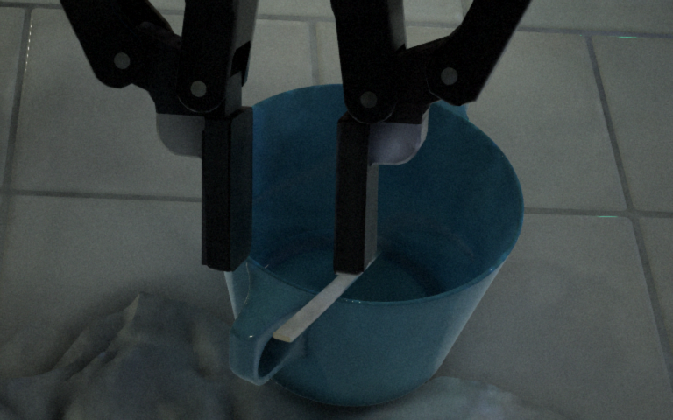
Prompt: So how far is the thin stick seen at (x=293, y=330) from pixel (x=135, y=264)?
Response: 17.1cm.

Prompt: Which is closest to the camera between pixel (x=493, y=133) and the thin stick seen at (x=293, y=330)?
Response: The thin stick seen at (x=293, y=330).

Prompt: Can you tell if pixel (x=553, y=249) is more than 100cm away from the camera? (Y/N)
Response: N.

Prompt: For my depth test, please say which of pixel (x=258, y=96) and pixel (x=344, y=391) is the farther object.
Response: Pixel (x=258, y=96).

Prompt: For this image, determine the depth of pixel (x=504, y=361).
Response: 55.4cm.

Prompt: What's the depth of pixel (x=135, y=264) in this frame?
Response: 56.8cm.

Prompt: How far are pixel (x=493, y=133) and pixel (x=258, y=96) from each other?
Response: 9.0cm.

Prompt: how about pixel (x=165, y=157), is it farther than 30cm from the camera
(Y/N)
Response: Y.

